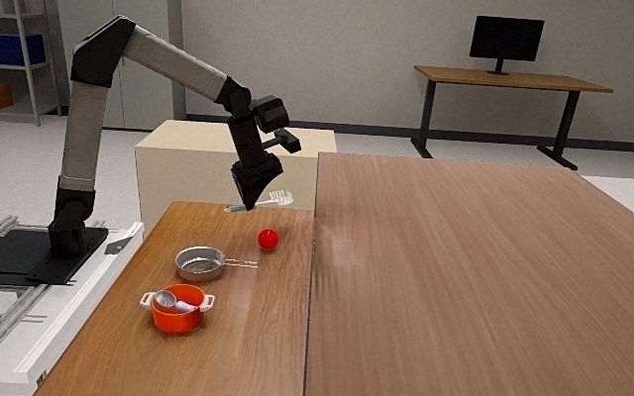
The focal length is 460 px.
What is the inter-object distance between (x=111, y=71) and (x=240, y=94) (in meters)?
0.229

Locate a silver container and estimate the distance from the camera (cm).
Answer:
(205, 259), 94.8 cm

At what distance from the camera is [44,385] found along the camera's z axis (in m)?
0.627

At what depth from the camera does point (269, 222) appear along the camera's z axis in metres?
1.130

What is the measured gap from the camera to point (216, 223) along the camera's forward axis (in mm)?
1106

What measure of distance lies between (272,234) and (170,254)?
0.217 meters

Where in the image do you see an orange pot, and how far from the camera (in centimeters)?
(180, 291), 80.0 centimeters

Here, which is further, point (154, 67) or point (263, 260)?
point (263, 260)

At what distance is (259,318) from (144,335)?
7.33 inches

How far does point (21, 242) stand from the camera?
91.4 cm

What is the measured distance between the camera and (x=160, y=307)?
0.749 metres

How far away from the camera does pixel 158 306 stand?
2.463 feet

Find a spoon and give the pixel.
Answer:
(160, 298)

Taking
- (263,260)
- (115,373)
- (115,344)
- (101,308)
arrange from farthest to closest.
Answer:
(263,260)
(101,308)
(115,344)
(115,373)

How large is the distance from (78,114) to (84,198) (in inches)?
6.06

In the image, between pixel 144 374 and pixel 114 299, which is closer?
pixel 144 374

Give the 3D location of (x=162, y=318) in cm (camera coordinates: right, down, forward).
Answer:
(-24.5, 19.1, 72.7)

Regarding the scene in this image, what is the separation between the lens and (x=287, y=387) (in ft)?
2.142

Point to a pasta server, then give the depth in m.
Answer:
[284, 201], 1.062 m

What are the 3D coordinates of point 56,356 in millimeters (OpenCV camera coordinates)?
(-929, 568, 1635)

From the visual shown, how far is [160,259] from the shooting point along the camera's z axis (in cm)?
93.9
